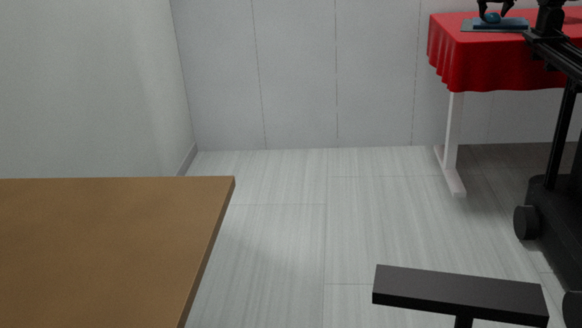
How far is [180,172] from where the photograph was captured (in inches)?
98.97

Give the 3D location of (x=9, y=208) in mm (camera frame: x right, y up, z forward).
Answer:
(-596, -94, 988)

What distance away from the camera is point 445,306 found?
73.1cm

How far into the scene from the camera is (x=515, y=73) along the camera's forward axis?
1864 mm

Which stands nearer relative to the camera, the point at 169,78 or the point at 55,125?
the point at 55,125

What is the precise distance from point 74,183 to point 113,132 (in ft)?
2.545

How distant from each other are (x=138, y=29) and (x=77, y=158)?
2.460 feet

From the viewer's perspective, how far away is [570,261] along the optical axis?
1.589m

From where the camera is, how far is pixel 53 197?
1016 mm

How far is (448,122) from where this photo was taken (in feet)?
7.574

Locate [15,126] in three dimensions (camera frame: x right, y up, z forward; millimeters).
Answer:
(-742, 102, 1255)

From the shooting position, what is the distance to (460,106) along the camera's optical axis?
2.230 metres

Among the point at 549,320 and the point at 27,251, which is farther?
the point at 549,320

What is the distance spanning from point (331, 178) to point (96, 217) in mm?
1630

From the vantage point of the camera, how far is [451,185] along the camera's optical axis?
2262mm

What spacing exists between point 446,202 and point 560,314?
72.4 cm

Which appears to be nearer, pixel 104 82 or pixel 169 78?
pixel 104 82
